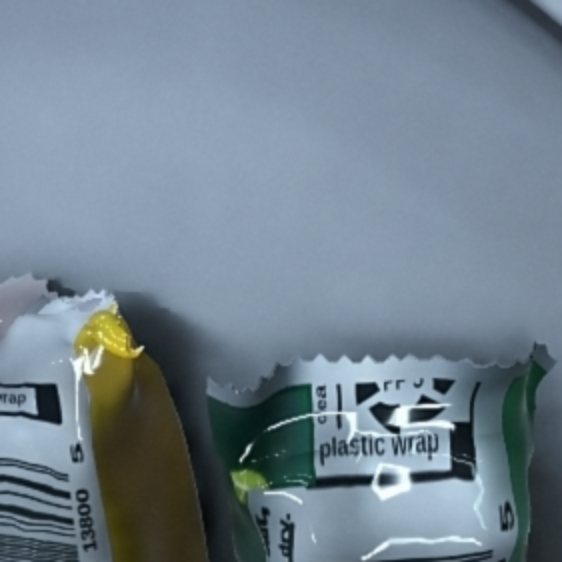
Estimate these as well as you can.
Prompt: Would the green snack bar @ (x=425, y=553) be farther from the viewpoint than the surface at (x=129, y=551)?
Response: no

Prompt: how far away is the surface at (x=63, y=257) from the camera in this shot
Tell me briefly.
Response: It's 5.3 in away.

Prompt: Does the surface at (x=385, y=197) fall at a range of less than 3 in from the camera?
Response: no

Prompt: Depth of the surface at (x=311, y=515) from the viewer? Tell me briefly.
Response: The surface at (x=311, y=515) sits about 3.7 in away.

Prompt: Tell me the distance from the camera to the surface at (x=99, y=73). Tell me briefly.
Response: Roughly 4.9 in.

